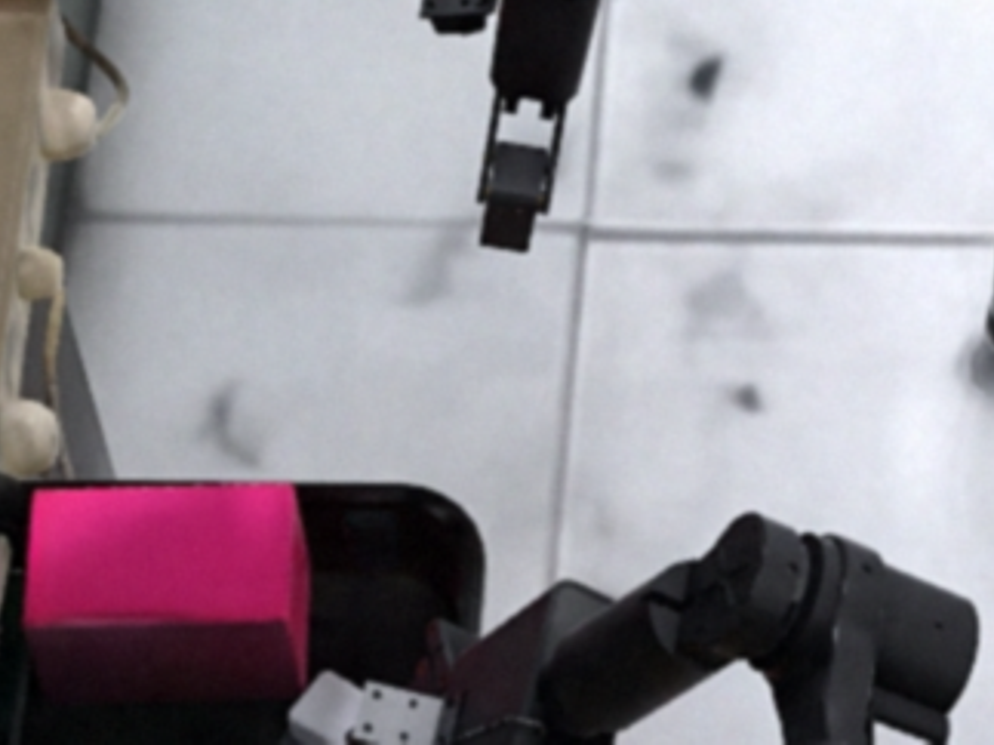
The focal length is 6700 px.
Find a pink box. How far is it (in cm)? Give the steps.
Position in the image: (180, 567)
Opposite edges: (25, 598), (310, 590)
Span in pixels = √((310 - 25)² + (598 - 590)²) = 285 px
Physical span ≈ 13.6 cm
Distance = focal length × physical span / span in pixels = 6700 × 13.6 / 285 = 319.7 cm
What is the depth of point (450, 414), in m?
3.885
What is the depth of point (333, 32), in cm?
404.4
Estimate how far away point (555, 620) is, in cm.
278.8
